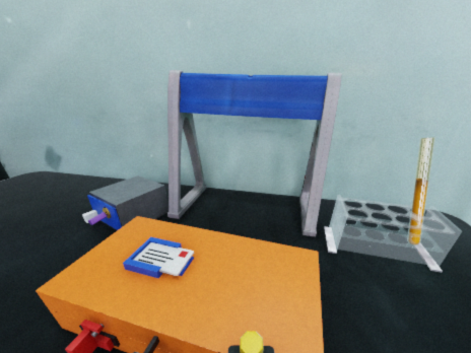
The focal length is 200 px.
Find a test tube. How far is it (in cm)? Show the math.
Location: (421, 169)
Endpoints: (417, 214), (427, 138)
Apparent span = √((427 - 417)² + (214 - 138)²) = 77 px
True span ≈ 12.2 cm
Distance from the camera = focal length · true span / apparent span = 200 · 12.2 / 77 = 31.7 cm
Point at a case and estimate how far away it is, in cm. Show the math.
Location: (253, 278)
Endpoints: (52, 314), (320, 304)
Apparent span = √((320 - 52)² + (314 - 304)²) = 268 px
True span ≈ 27.6 cm
Distance from the camera = focal length · true span / apparent span = 200 · 27.6 / 268 = 20.6 cm
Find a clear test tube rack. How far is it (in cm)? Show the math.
Location: (361, 238)
Endpoints: (387, 257), (397, 203)
Apparent span = √((397 - 387)² + (257 - 203)²) = 55 px
True span ≈ 9.7 cm
Distance from the camera = focal length · true span / apparent span = 200 · 9.7 / 55 = 35.3 cm
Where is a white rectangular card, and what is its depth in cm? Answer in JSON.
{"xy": [171, 262], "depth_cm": 23.2}
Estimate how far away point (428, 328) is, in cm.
24.7
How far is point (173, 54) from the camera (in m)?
0.45
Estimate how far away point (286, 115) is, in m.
0.35
